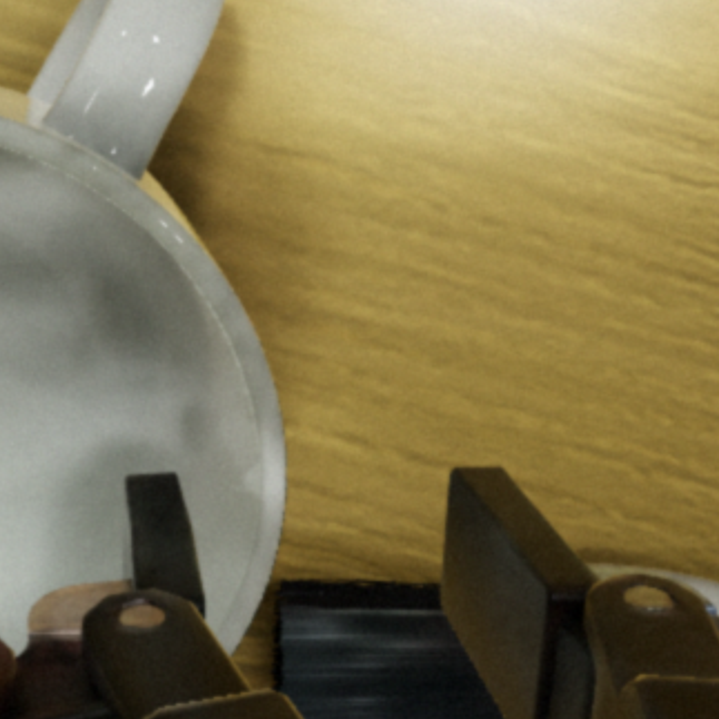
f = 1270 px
How distant is the surface at (524, 221) from the surface at (570, 671)? Spell it out.
Answer:
One hundred sixty-four millimetres.
How distant is the surface at (539, 579) from the surface at (390, 484)? Spell it out.
Answer:
One hundred fifty-nine millimetres.
How distant is the surface at (544, 446) from the surface at (70, 257)? Spell it out.
Answer:
One hundred twenty millimetres.
Estimate the distance between the camera and the surface at (524, 221). Spell it out.
Answer:
Two hundred eighty-eight millimetres.
Can you tell if the surface at (570, 671) is more than 300 millimetres away from the camera? Reply YES or NO.
Answer:
NO.
how far away is the surface at (428, 266) from the camera in this shot
Spell it out.
Answer:
Two hundred eighty-six millimetres.
